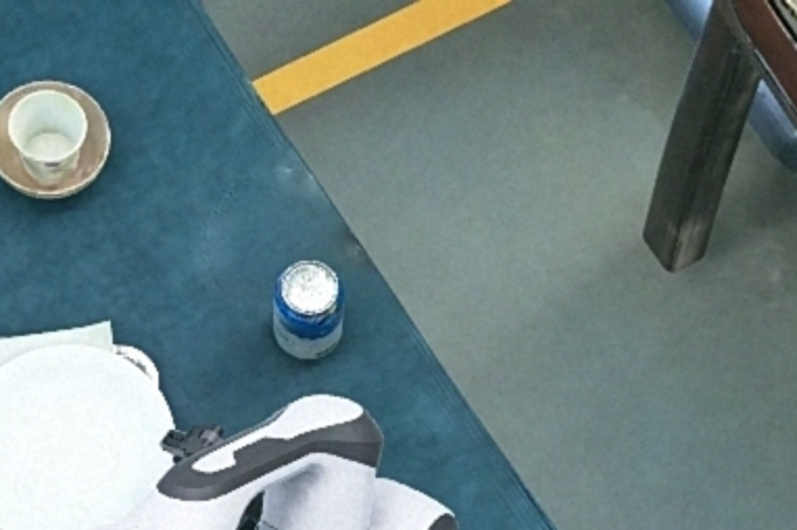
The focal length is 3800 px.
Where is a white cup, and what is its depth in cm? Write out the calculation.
Pixel: (51, 155)
Edges: (31, 94), (70, 173)
Size in pixels = √((70 − 31)² + (173 − 94)²) = 88 px
Physical size ≈ 8.9 cm
Depth = focal length × physical size ÷ size in pixels = 3800 × 8.9 ÷ 88 = 384.3 cm
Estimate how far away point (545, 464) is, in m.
4.562
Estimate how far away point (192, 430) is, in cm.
355.1
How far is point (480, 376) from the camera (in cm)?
458.4
